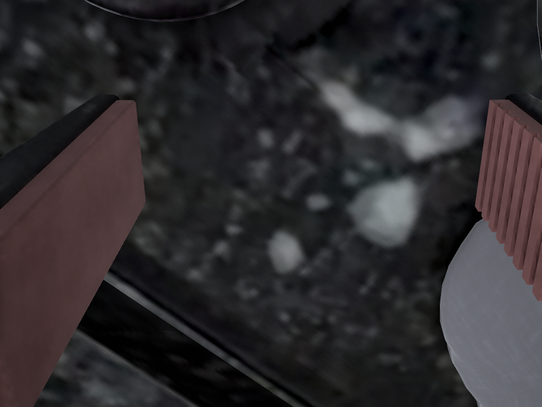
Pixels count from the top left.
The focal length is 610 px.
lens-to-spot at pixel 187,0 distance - 0.123 meters
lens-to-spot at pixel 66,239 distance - 0.072 meters
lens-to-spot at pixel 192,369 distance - 0.154 meters
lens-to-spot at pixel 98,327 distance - 0.143 meters
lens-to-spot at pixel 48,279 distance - 0.067 meters
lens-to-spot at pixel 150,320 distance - 0.158 meters
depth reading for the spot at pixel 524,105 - 0.094 meters
